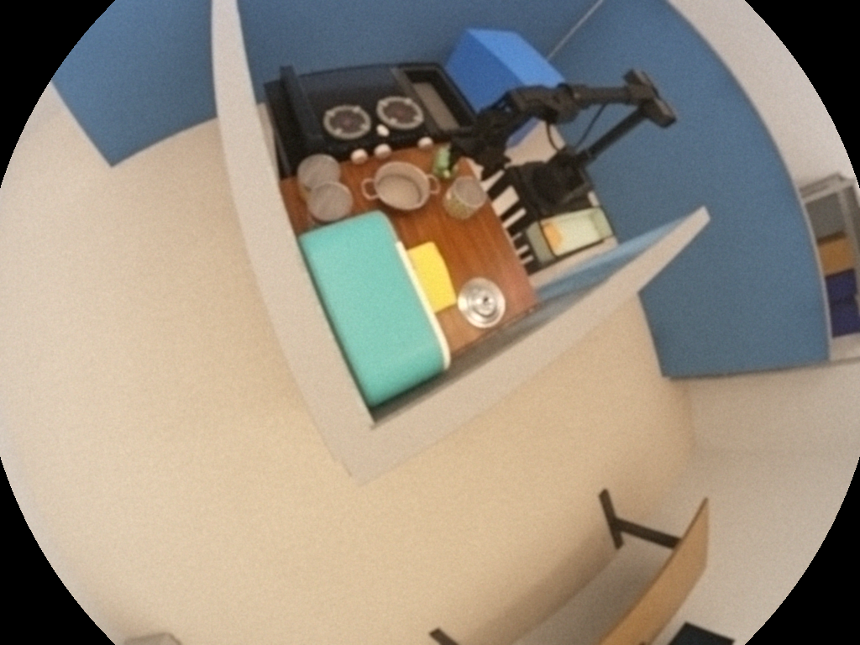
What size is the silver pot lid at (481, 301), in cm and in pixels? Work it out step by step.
Physical size ≈ 9.2 cm
Edge pixels: (481, 278), (481, 328)
Size in pixels = 328 − 278 = 50 px
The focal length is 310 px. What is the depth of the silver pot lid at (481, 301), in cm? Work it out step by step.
Distance from the camera = focal length × physical size / size in pixels = 310 × 9.2 / 50 = 57.0 cm
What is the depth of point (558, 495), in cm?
135.0
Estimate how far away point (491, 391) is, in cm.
35.3
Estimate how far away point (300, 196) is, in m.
0.47
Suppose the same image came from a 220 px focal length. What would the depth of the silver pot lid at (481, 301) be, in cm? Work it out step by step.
Distance from the camera = focal length × physical size / size in pixels = 220 × 9.2 / 50 = 40.5 cm
